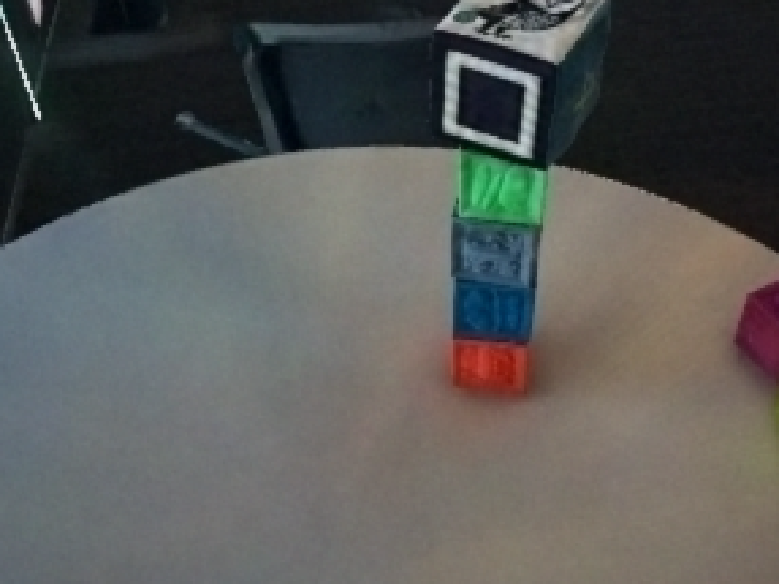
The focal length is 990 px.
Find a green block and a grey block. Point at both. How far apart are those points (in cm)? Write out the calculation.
Green block: pixel (511, 202), depth ≈ 61.6 cm
Grey block: pixel (511, 259), depth ≈ 64.4 cm
Gap in the image plane ≈ 3.6 cm
Depth gap = 64.4 − 61.6 = 2.8 cm
Distance = √(gap in the image plane² + depth gap²) = √(3.6² + 2.8²) = 4.6 cm
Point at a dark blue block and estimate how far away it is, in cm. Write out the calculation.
Pixel: (481, 319)
Edges: (453, 301), (534, 301)
Span in the image = 534 − 453 = 81 px
Physical span ≈ 5.5 cm
Distance from the camera = focal length × physical span ÷ span in the image = 990 × 5.5 ÷ 81 = 67.2 cm
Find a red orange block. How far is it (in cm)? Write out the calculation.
Pixel: (511, 373)
Edges: (453, 361), (529, 368)
Span in the image = √((529 − 453)² + (368 − 361)²) = 76 px
Physical span ≈ 5.5 cm
Distance from the camera = focal length × physical span ÷ span in the image = 990 × 5.5 ÷ 76 = 71.6 cm
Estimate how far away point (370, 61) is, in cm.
131.8
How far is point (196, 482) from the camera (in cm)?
69.4
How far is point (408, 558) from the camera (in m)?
0.641
